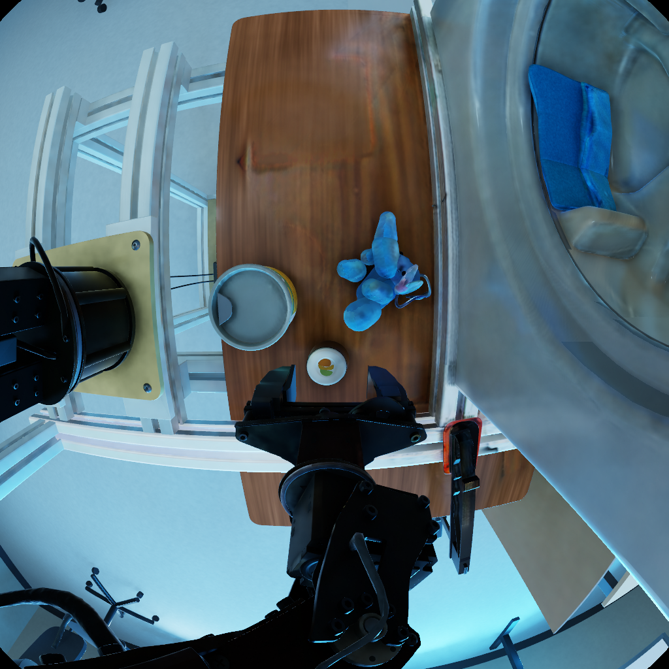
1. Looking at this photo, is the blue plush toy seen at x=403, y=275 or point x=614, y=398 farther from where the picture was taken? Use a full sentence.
Given the blue plush toy seen at x=403, y=275 and point x=614, y=398, the farther one from the lens is the blue plush toy seen at x=403, y=275.
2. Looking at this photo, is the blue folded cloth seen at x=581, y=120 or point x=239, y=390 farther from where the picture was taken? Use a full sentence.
Given the blue folded cloth seen at x=581, y=120 and point x=239, y=390, the farther one from the lens is point x=239, y=390.
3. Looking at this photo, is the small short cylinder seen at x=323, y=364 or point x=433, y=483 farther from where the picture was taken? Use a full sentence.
Given the small short cylinder seen at x=323, y=364 and point x=433, y=483, the farther one from the lens is point x=433, y=483.
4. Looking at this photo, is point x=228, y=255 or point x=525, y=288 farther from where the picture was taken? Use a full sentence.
Given point x=228, y=255 and point x=525, y=288, the farther one from the lens is point x=228, y=255.
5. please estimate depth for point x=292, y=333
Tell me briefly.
The depth of point x=292, y=333 is 29 cm.
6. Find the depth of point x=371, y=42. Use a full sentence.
In this image, the depth of point x=371, y=42 is roughly 23 cm.
